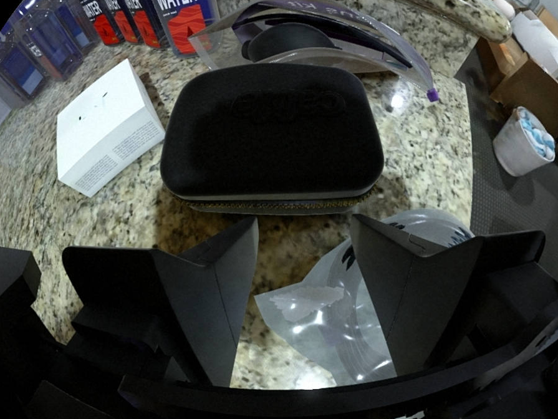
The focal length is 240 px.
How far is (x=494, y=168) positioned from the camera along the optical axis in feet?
3.59

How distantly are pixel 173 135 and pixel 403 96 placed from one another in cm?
21.6

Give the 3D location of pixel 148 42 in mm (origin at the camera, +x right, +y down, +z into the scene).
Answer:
(-178, -224, 232)

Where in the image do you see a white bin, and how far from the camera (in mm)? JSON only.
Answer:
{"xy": [524, 130], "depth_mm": 813}

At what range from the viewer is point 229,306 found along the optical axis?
0.222ft

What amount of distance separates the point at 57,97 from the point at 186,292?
18.27 inches

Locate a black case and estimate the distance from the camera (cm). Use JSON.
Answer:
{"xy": [224, 126], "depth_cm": 12.5}

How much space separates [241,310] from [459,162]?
22.6 cm

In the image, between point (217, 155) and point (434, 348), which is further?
point (217, 155)

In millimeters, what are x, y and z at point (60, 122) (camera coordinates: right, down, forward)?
(-226, -91, 162)

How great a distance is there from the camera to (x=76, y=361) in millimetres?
32

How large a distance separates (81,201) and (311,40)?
0.834ft

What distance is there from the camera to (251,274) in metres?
0.09

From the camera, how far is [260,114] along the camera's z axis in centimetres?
12.3

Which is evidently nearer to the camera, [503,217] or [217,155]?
[217,155]

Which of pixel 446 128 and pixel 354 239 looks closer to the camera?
pixel 354 239

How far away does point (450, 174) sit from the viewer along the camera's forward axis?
0.578 ft

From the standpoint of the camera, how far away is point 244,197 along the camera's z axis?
0.13m

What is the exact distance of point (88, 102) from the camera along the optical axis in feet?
0.54
